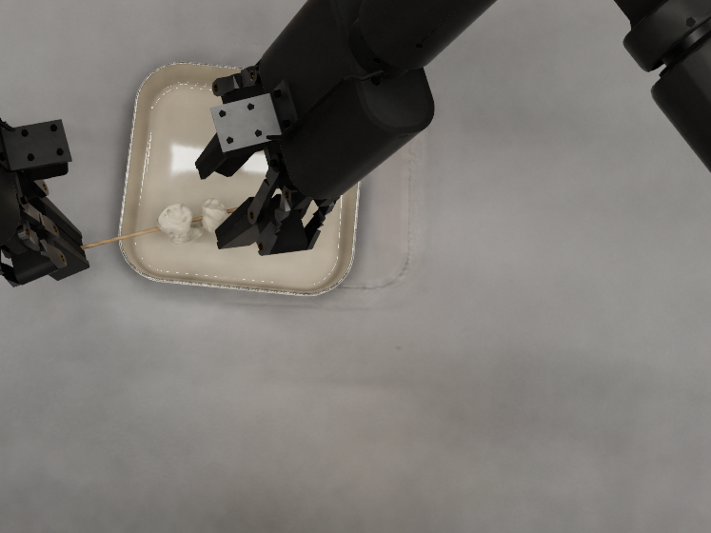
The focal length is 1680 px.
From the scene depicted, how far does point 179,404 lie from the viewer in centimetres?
106.2

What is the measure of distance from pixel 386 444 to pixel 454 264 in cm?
12.8

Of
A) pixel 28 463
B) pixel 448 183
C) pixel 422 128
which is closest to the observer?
pixel 422 128

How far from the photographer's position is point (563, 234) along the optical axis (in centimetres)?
111.5

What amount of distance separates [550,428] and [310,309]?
0.563ft

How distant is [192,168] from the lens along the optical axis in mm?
1103

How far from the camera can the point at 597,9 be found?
3.819 ft

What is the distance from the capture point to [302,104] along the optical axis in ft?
2.974

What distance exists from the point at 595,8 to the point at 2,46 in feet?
1.326

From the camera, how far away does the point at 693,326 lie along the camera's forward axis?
1105 mm

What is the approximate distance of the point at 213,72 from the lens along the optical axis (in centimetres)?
111.3

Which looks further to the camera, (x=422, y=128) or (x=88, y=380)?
(x=88, y=380)

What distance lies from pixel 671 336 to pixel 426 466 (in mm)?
185

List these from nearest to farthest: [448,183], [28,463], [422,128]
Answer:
[422,128], [28,463], [448,183]

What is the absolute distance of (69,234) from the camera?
3.358ft

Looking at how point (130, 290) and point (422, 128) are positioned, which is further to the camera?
point (130, 290)

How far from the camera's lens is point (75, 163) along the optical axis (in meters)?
1.101

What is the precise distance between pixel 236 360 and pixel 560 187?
24.6 centimetres

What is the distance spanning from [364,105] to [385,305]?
0.261 m

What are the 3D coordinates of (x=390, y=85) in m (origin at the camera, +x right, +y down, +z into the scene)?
(0.018, -0.093, 0.866)

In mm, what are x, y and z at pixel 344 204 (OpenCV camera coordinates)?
(-7, -41, 1104)

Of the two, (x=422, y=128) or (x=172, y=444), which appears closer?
(x=422, y=128)

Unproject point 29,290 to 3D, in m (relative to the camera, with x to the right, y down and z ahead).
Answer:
(-0.208, 0.015, 1.074)
